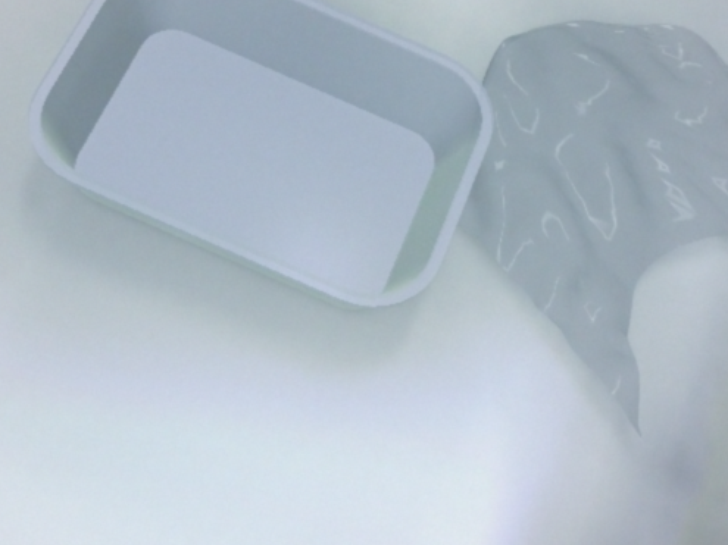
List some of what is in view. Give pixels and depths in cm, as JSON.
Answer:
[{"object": "light gray food box", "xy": [293, 103], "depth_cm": 48.8}, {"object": "light gray wrapping", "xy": [668, 149], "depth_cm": 50.0}]

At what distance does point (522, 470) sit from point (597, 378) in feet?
0.177

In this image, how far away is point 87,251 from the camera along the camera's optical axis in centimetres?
45.0

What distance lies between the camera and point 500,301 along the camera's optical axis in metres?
0.474

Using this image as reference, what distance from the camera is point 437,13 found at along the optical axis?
52.3 centimetres

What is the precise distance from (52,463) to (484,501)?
0.169 metres

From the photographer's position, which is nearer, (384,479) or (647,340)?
(384,479)

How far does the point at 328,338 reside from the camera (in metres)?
0.455

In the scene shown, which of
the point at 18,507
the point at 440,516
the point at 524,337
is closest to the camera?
the point at 18,507

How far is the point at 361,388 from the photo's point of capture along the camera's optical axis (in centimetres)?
44.9

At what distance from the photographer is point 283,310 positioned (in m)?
0.455

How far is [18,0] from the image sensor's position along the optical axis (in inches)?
19.14

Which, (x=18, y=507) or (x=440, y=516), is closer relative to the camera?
(x=18, y=507)

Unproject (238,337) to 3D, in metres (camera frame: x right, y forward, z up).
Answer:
(-0.051, 0.448, -0.026)

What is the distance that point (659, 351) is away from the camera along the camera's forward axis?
18.86 inches

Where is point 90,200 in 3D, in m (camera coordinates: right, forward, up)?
(-0.114, 0.458, 0.030)

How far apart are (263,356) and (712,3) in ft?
0.966

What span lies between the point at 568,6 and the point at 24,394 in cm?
31.3
